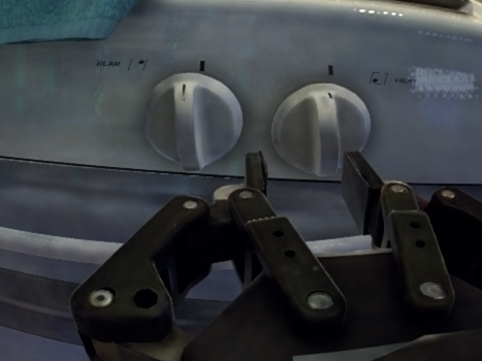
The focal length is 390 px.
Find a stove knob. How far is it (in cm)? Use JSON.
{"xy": [315, 117], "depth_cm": 20.1}
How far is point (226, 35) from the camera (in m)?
0.215
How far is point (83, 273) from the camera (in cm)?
31.7
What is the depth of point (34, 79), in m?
0.229
